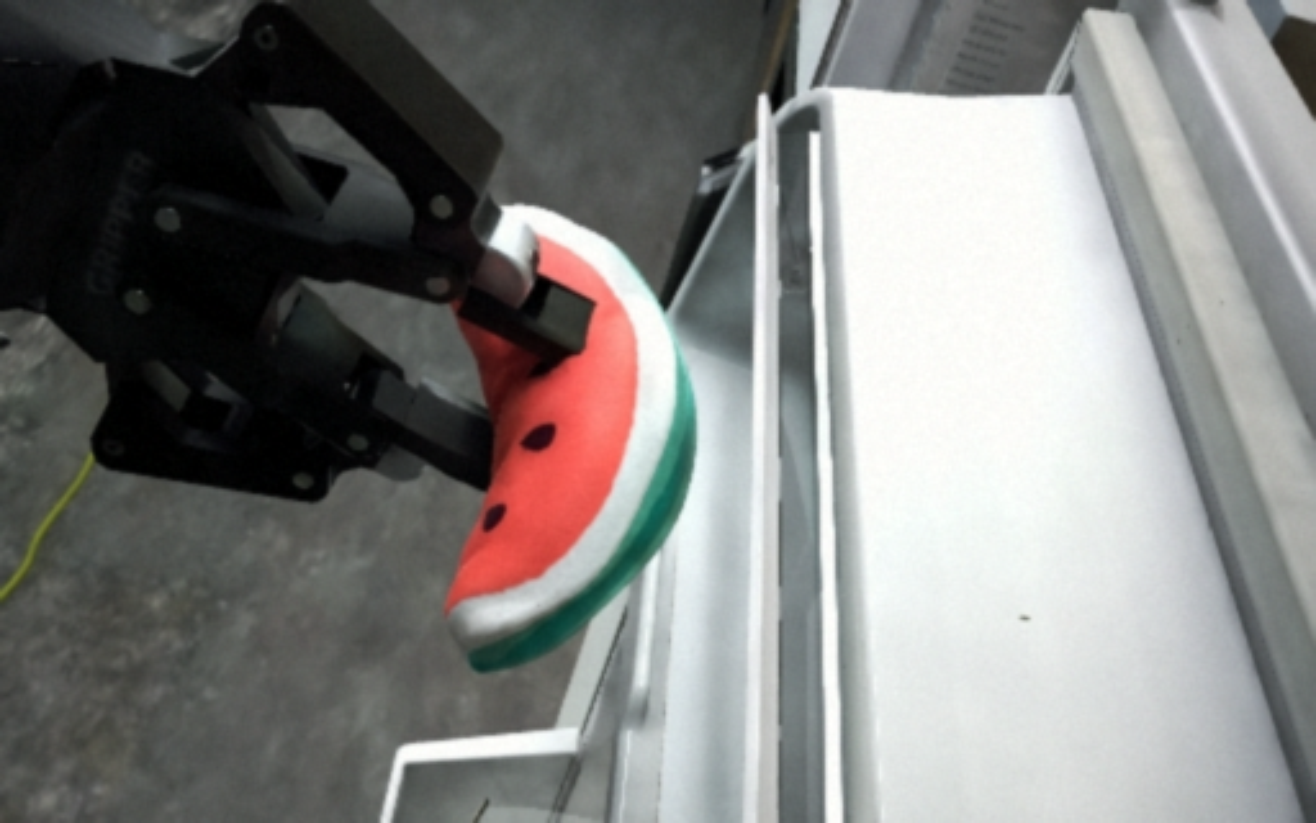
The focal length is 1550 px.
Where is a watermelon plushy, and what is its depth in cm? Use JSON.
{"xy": [515, 592], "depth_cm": 31.1}
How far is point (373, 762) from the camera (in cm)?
224.7
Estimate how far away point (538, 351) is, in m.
0.343
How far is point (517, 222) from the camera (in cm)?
34.4
